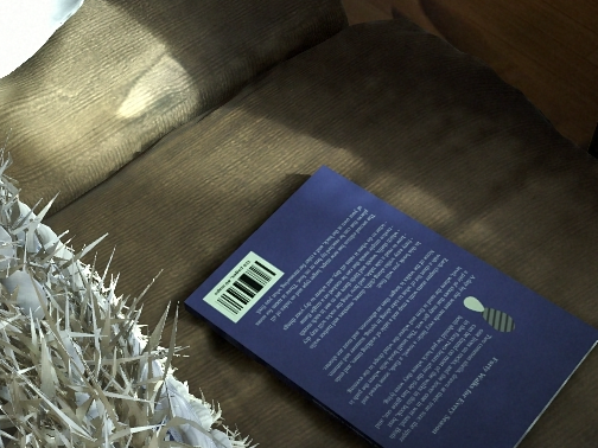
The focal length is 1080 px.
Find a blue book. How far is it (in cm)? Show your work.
Location: (445, 354)
Endpoints: (261, 225), (533, 424)
Size in pixels = √((533 − 261)² + (424 − 225)²) = 337 px
Real size ≈ 22.8 cm
Distance = focal length × real size ÷ size in pixels = 1080 × 22.8 ÷ 337 = 73.1 cm
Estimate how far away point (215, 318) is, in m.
0.72
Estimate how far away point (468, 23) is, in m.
1.62
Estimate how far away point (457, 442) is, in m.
0.66
